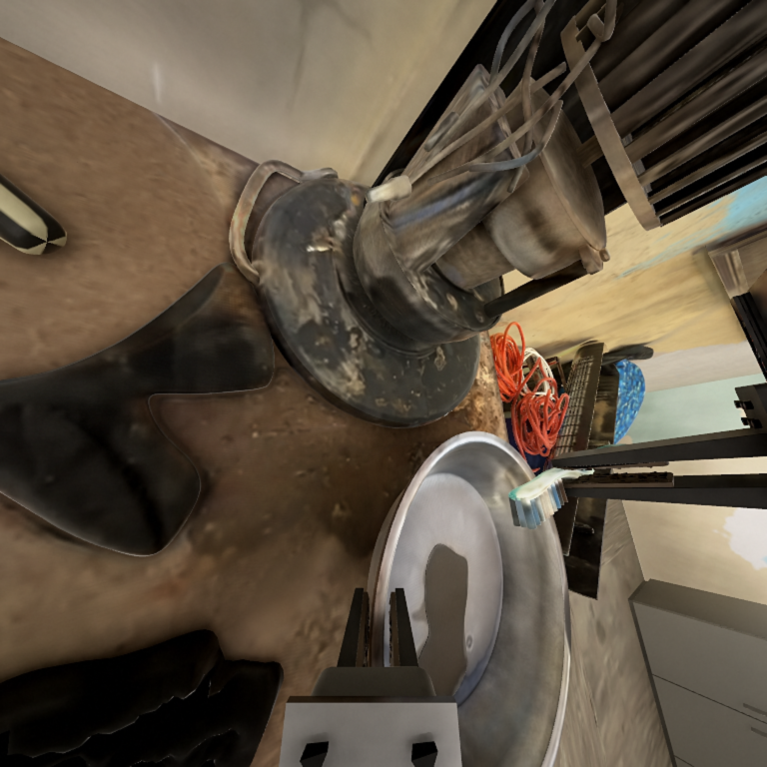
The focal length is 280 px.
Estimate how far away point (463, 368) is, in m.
0.27
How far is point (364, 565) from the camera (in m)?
0.19
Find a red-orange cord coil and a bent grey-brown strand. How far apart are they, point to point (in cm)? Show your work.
Red-orange cord coil: pixel (519, 425), depth: about 58.1 cm
Bent grey-brown strand: pixel (253, 276), depth: about 18.3 cm
Difference in the image plane: about 40.3 cm
Depth difference = 58.1 - 18.3 = 39.8 cm
Total distance = sqrt(difference in the image plane^2 + depth difference^2) = sqrt(40.3^2 + 39.8^2) = 56.6 cm
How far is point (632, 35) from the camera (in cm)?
8.9
